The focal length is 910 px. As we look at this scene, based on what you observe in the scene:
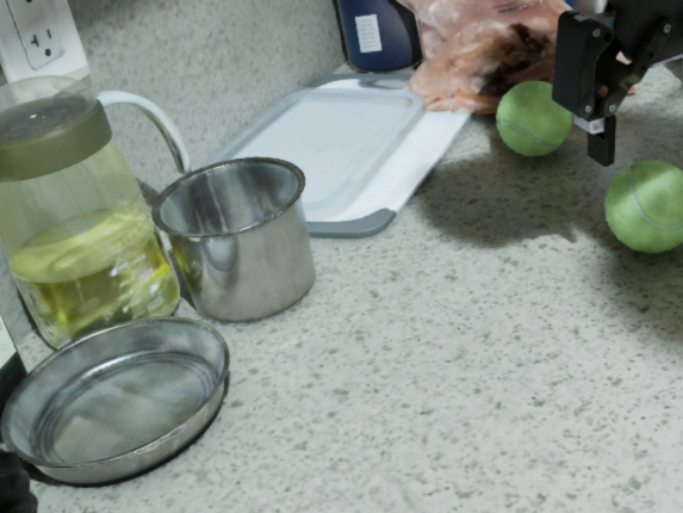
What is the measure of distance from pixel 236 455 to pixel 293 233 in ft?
0.528

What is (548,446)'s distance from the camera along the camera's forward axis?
50.3 cm

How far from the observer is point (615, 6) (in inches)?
20.26

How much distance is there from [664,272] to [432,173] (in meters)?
0.249

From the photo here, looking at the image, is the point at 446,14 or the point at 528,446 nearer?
the point at 528,446

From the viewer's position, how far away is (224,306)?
2.134 feet

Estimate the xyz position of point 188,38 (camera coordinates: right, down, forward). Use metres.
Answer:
(-0.131, -0.191, 0.816)

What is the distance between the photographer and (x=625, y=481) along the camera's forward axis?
0.471 m

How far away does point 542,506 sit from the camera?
1.542 feet

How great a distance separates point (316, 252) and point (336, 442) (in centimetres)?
21.1

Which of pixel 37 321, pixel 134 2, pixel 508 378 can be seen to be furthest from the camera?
pixel 134 2

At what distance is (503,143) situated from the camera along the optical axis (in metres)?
0.818

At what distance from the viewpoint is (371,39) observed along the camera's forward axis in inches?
38.86

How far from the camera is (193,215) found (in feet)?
2.274

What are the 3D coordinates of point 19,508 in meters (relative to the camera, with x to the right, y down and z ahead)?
(-0.162, 0.128, 0.511)

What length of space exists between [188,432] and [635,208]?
317 millimetres
